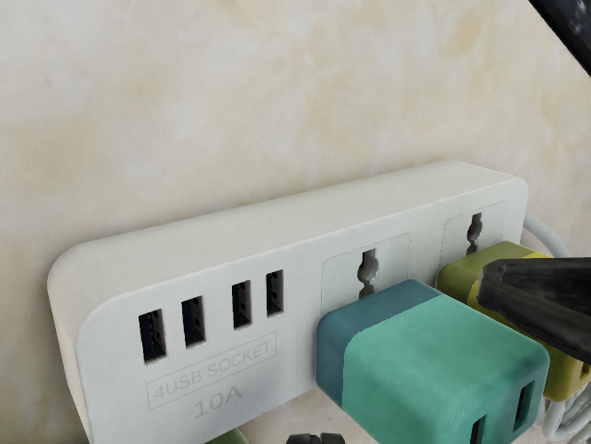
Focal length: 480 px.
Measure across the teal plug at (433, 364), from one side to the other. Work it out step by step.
Actual span: about 4.3 cm
Opposite edges: (368, 434), (481, 313)
Apparent span = sqrt((481 - 368)^2 + (434 - 313)^2) = 166 px
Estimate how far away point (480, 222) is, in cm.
16.8
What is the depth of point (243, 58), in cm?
13.1
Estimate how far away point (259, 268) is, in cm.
11.6
